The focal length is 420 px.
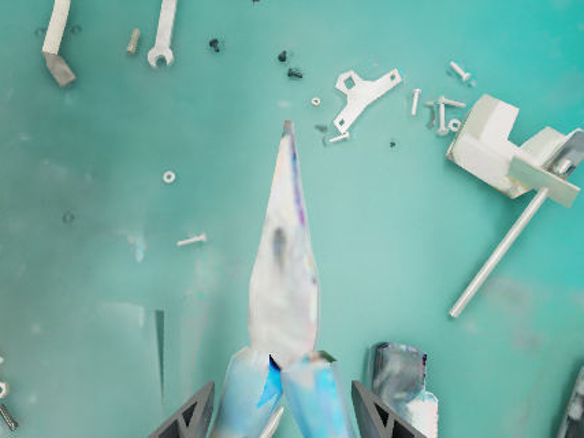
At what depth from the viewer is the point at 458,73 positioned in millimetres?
292

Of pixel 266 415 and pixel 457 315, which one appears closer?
pixel 266 415

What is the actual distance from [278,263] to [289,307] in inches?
0.47

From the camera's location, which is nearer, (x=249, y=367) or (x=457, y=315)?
(x=249, y=367)

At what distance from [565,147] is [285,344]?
0.208 m

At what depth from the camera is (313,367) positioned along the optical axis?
10.1cm

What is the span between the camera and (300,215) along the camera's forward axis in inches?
4.54

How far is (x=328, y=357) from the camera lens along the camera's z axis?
0.348ft

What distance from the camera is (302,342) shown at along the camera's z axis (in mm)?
106

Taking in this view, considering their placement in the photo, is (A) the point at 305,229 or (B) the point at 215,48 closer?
(A) the point at 305,229

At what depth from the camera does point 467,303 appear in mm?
241

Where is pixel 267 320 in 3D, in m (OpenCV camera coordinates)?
(-0.006, 0.026, 0.109)

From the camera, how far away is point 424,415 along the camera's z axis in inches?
8.40

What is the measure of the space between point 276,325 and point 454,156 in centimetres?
20.2

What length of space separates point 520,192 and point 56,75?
1.010ft

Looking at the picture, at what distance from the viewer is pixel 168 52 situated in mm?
287

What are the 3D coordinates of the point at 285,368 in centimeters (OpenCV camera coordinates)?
(-0.2, 3.7, 10.5)
